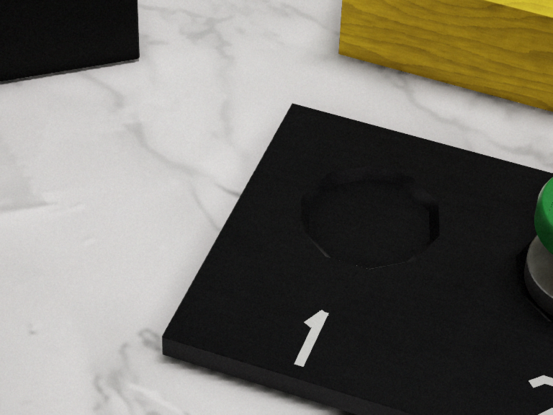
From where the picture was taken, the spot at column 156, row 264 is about 18 in away.
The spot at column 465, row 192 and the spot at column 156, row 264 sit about 3 in from each other.
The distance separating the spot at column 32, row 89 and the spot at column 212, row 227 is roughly 3 in.
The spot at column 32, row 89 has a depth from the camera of 19 in.
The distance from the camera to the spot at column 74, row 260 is 18 in.
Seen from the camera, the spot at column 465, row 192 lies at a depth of 18 in.
